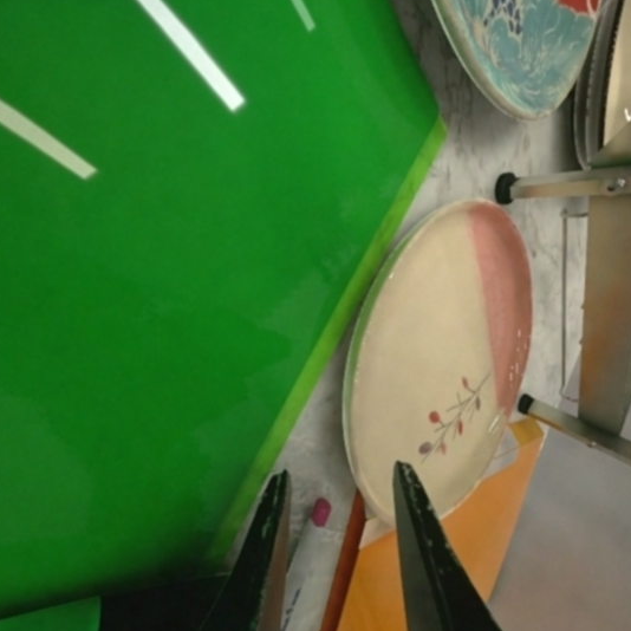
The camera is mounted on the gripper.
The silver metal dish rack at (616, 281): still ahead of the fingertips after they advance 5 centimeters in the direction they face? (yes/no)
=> Yes.
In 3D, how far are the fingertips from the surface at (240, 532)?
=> The gap is 6.4 centimeters.
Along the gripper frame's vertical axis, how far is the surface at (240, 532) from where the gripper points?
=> In the gripper's own frame, the vertical correction needed to align with the surface at (240, 532) is 4.1 centimeters down.
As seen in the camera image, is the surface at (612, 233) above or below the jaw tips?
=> In the camera image, the surface at (612, 233) is above the jaw tips.
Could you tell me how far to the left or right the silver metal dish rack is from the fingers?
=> 20.0 centimeters right, roughly.
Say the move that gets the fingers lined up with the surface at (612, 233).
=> About 18.4 centimeters right and 8.9 centimeters up.
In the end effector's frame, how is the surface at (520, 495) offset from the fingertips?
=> It's 22.9 centimeters right, 23.5 centimeters down and 18.8 centimeters forward in the gripper's frame.
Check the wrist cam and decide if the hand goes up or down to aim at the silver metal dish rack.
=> Shift up.
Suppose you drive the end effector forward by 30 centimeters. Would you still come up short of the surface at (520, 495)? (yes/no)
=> No.
